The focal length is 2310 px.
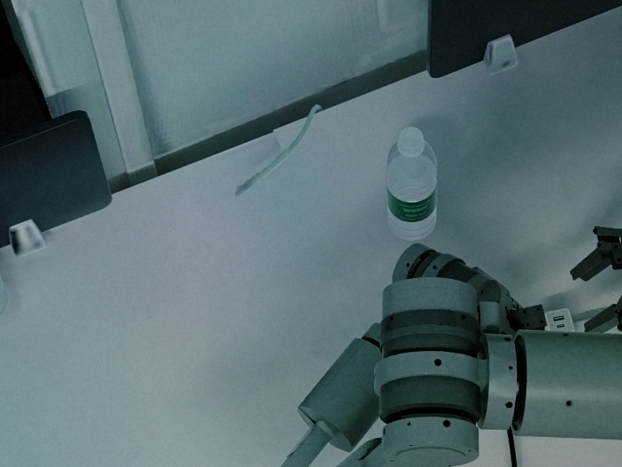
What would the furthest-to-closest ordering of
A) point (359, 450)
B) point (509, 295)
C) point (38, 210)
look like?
point (38, 210)
point (509, 295)
point (359, 450)

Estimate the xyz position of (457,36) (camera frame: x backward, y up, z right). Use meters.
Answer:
(-2.862, 0.244, 0.182)

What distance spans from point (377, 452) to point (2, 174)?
32.51 inches

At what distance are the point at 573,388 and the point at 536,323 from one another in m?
0.632

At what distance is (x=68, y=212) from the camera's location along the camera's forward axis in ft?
9.384

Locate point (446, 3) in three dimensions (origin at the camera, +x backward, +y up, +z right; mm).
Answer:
(-2774, 276, 163)

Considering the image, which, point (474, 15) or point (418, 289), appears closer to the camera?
point (418, 289)

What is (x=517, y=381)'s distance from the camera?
2.000 meters

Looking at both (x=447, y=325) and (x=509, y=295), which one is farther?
(x=509, y=295)

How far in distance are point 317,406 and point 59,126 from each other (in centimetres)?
53.5

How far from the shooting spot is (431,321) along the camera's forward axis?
1.996 metres

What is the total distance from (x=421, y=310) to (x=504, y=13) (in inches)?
36.82

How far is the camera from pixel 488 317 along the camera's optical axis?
204.3 cm

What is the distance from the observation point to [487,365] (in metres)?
1.997

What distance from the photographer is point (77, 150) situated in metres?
2.734

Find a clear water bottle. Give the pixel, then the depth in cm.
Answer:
(407, 208), 277.3 cm

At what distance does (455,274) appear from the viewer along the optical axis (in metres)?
2.392

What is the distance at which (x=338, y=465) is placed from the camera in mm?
2153
